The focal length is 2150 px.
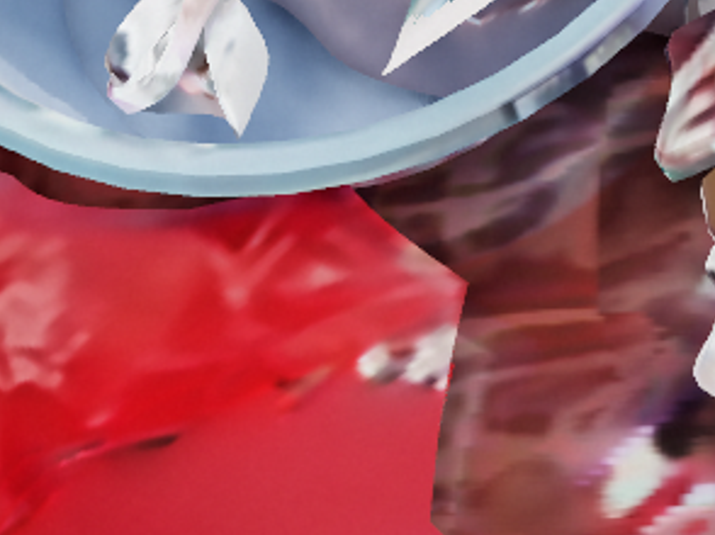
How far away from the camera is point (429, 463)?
725mm

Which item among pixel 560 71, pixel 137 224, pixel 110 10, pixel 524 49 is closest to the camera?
pixel 560 71

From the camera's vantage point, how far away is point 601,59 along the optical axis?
711 millimetres

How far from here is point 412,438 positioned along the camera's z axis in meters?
0.728

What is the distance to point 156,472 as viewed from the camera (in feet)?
2.401

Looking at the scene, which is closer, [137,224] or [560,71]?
[560,71]

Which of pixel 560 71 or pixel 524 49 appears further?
pixel 524 49

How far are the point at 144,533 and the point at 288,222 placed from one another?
4.55 inches

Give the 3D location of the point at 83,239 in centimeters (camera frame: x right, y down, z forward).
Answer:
(-9.5, -1.0, 75.1)

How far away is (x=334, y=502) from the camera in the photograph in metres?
0.728

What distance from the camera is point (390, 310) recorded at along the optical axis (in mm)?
736

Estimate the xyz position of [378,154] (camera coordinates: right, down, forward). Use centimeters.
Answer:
(0.7, -3.7, 70.1)

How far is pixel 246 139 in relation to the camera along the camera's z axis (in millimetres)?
836

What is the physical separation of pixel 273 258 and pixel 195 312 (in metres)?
0.032

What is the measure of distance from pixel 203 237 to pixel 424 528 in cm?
12.6

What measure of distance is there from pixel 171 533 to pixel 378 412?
0.080 m

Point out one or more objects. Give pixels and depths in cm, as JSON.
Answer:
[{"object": "red plastic bag", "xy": [49, 455], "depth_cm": 74.0}]

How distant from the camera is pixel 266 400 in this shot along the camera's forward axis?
73.6 centimetres
